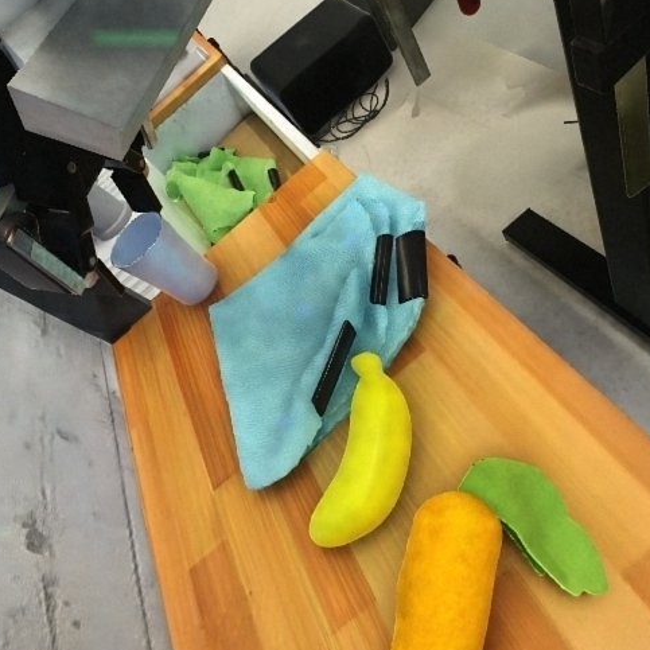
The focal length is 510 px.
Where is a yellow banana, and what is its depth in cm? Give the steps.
Position in the image: (382, 475)
Endpoints: (346, 543), (388, 378)
Size in pixels = √((388 - 346)² + (543 - 378)²) = 170 px
Physical size ≈ 7.8 cm
Depth = focal length · physical size / size in pixels = 510 · 7.8 / 170 = 23.4 cm
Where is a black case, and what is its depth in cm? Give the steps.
Position in the image: (312, 78)
Endpoints: (275, 103), (375, 21)
Size in pixels = √((375 - 275)² + (103 - 21)²) = 129 px
Physical size ≈ 37.2 cm
Depth = focal length · physical size / size in pixels = 510 · 37.2 / 129 = 147.1 cm
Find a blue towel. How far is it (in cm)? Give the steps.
Position in the image: (369, 288)
Endpoints: (229, 407), (425, 235)
Size in pixels = √((425 - 229)² + (407 - 235)²) = 261 px
Physical size ≈ 15.7 cm
Depth = focal length · physical size / size in pixels = 510 · 15.7 / 261 = 30.7 cm
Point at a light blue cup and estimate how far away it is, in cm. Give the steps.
Position in the image: (152, 249)
Endpoints: (153, 285), (180, 235)
Size in pixels = √((180 - 153)² + (285 - 235)²) = 57 px
Physical size ≈ 4.2 cm
Depth = focal length · physical size / size in pixels = 510 · 4.2 / 57 = 37.6 cm
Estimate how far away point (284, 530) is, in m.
0.265
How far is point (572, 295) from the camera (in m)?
0.877
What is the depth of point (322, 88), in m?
1.438
